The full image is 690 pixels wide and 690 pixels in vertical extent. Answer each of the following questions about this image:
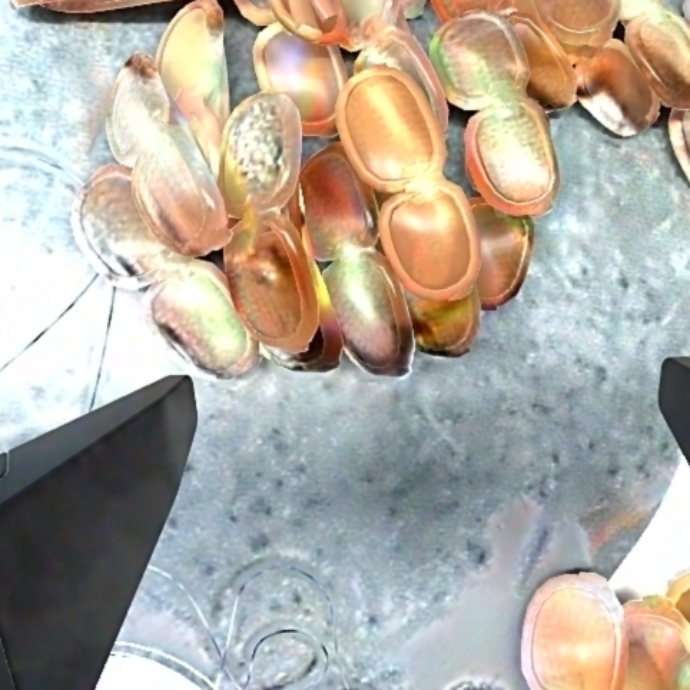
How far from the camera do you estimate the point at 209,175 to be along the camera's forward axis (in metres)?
0.20

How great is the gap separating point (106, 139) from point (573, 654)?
30.2 cm

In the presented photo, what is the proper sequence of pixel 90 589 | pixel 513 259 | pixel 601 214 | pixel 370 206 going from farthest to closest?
pixel 601 214 > pixel 513 259 > pixel 370 206 > pixel 90 589

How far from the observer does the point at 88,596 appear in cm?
7.9

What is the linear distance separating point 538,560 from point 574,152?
20.3cm

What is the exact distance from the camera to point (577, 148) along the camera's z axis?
282 millimetres

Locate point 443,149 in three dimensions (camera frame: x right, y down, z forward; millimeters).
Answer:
(42, -83, 227)

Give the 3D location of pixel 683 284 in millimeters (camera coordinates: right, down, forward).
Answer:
(180, -34, 291)

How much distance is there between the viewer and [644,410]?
28.8 centimetres

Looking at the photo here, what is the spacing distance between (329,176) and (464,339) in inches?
3.73

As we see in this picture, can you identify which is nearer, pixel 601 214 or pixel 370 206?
pixel 370 206

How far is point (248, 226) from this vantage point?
8.63 inches

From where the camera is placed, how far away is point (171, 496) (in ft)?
0.33

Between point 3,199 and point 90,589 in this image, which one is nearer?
point 90,589

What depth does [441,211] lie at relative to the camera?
0.23 m

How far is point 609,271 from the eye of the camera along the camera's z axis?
0.28 meters

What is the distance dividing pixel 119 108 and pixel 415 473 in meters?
0.21

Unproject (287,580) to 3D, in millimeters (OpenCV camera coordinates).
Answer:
(-24, 98, 264)

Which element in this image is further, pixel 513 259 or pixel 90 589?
pixel 513 259

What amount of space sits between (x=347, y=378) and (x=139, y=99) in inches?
5.85

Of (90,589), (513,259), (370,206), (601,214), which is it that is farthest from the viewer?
(601,214)

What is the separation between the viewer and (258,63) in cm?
24.4

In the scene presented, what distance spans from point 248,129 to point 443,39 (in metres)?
0.11
